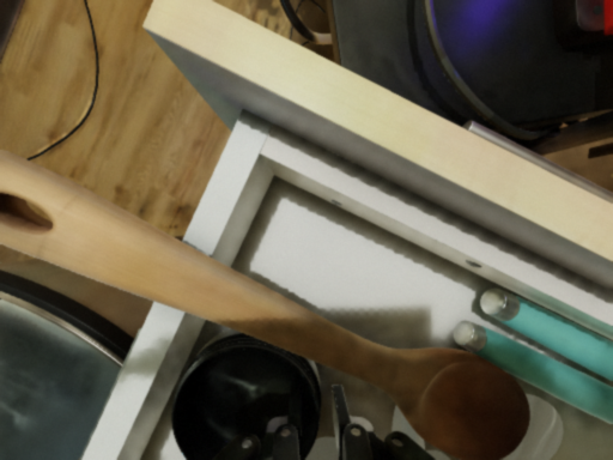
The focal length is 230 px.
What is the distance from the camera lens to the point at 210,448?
158mm

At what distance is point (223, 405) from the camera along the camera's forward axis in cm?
16.7

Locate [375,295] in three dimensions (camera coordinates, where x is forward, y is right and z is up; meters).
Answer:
(0.168, 0.050, -0.048)

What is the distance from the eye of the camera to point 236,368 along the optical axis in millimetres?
166

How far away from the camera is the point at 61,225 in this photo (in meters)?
0.082

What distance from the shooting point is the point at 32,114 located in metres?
0.861

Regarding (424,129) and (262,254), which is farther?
(262,254)

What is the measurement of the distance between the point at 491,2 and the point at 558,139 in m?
0.109

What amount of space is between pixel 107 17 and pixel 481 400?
141.0cm

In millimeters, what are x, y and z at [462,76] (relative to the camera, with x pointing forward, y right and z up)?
(150, 102, 100)

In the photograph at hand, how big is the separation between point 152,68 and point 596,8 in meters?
1.132

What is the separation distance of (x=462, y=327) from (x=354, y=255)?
90 millimetres

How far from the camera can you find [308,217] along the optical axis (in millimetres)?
165

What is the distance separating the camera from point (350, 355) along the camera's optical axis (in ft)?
0.382

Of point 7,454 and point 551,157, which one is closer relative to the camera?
point 7,454

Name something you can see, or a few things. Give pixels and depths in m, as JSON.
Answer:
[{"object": "wooden spoon", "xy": [485, 394], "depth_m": 0.161}]

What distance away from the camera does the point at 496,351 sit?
0.496ft
